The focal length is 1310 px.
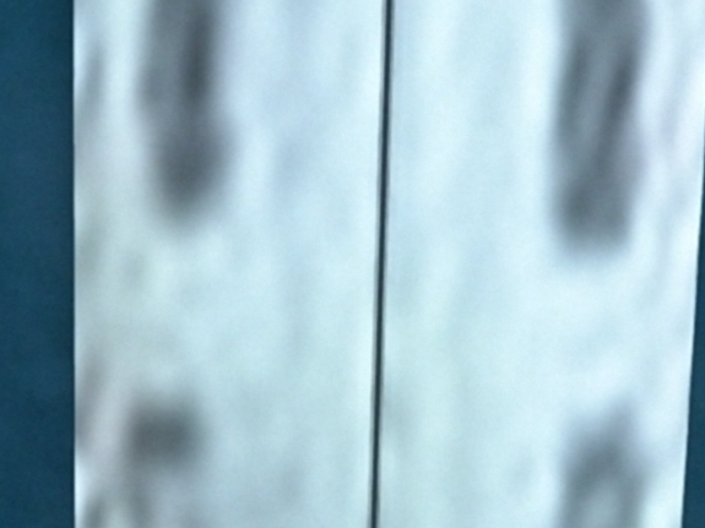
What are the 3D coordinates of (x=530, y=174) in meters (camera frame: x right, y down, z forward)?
(0.017, -0.009, 0.127)

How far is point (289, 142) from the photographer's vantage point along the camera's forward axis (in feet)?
0.417

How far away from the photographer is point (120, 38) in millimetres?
127

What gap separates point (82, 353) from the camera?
13.0 cm

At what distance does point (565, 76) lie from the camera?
12.6cm

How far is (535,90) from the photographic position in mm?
126

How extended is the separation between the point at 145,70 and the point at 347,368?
3.5cm

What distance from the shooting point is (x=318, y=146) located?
12.7 cm

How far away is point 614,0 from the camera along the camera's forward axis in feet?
0.409

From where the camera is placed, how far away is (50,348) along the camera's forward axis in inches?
8.27

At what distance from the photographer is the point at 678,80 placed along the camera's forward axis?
0.125 metres

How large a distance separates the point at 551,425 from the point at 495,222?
0.021m

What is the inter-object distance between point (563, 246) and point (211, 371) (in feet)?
0.120

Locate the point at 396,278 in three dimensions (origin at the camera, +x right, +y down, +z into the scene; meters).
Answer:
(0.004, 0.001, 0.128)

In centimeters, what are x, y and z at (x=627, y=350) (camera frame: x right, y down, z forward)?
(2.7, 0.8, 12.8)

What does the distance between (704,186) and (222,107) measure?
10.1 centimetres
